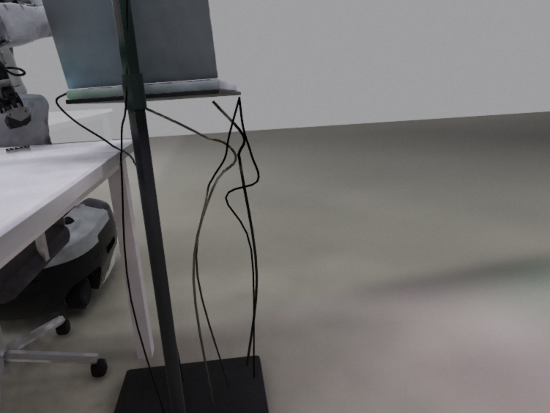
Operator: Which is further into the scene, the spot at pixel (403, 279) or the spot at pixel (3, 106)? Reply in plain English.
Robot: The spot at pixel (403, 279) is deeper.
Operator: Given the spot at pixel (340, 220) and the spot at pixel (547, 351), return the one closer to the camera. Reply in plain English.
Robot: The spot at pixel (547, 351) sits closer.
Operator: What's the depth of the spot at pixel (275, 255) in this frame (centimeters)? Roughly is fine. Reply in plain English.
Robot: Roughly 215 cm.
